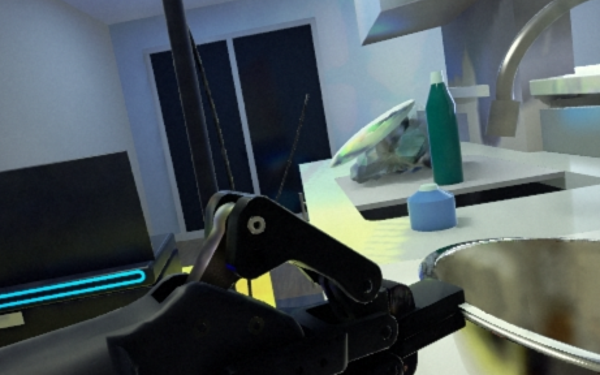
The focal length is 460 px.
Q: Looking at this photo, what's the depth of the spot at pixel (x=81, y=289)?
[A] 82.9cm [B] 55.8cm
A: A
Q: Looking at this photo, what's the depth of the laptop near (x=42, y=222)?
[A] 163.2cm [B] 81.9cm [C] 20.6cm [D] 41.1cm
A: B
Q: Looking at this photo, what's the depth of the spot at pixel (x=588, y=192)?
[A] 74.9cm [B] 673.2cm [C] 155.7cm [D] 323.8cm
A: A
Q: Looking at this photo, what's the depth of the spot at pixel (x=539, y=266)?
[A] 14.1cm [B] 29.5cm [C] 20.4cm
A: B
Q: Looking at this photo, what's the depth of the spot at pixel (x=11, y=363)?
[A] 10.3cm [B] 15.2cm
A: A
Q: Looking at this photo, what's the depth of the spot at pixel (x=506, y=219)?
[A] 38.2cm [B] 67.3cm
A: B
